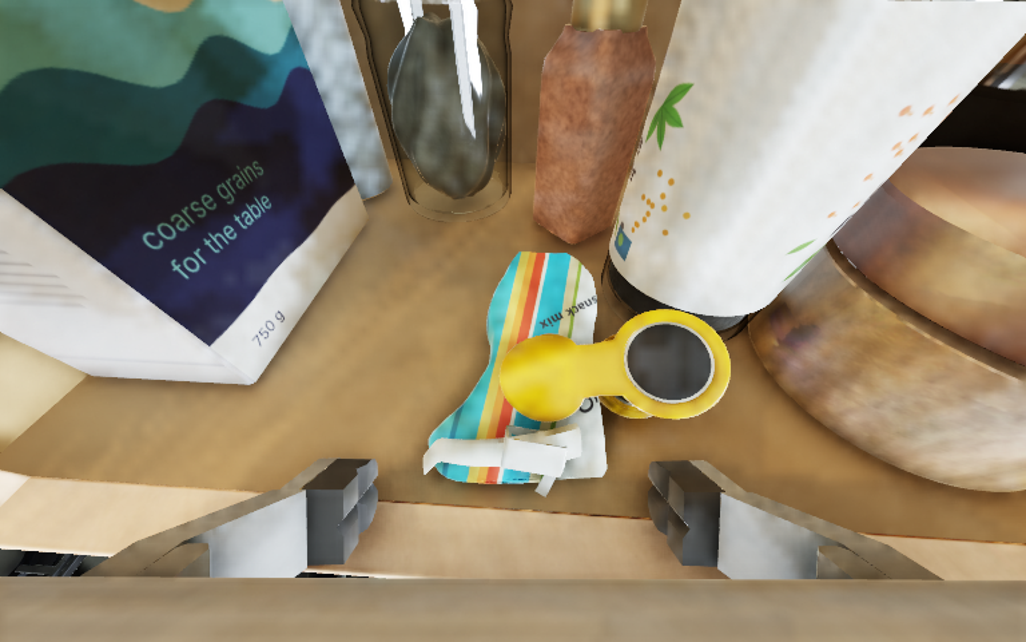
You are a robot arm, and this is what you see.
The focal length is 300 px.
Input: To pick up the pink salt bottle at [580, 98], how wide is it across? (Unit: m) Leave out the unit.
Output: 0.054
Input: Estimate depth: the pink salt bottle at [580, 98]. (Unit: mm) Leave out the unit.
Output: 139
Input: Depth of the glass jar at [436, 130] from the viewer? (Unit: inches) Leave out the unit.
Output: 6.4
